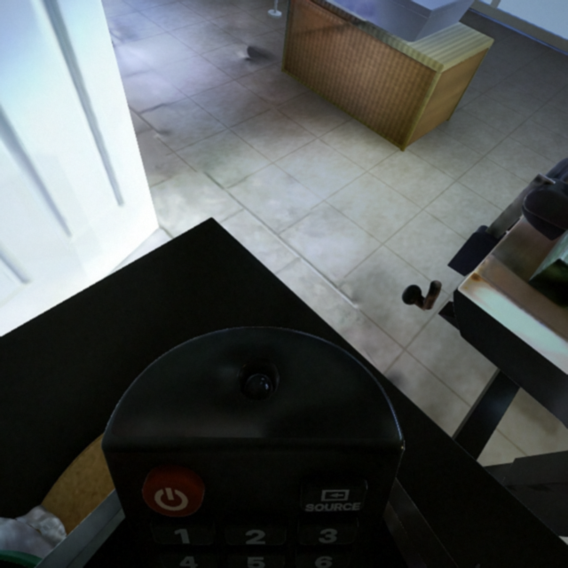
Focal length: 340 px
Of point [453, 515] and the black remote near [231, 422], the one sitting further away is point [453, 515].
The scene depth at point [319, 381] is 55 millimetres.
The estimated depth of point [381, 435] from the camera is 50 millimetres.
The range from the camera to point [222, 272] is 290 millimetres.
In camera coordinates, point [543, 206] has a depth of 344 millimetres.
The real-world distance between point [222, 272] and the black remote near [231, 422] is approximately 246 millimetres.
The camera is separated from point [205, 231] by 311 millimetres.
The scene depth at point [504, 550] is 208 millimetres.
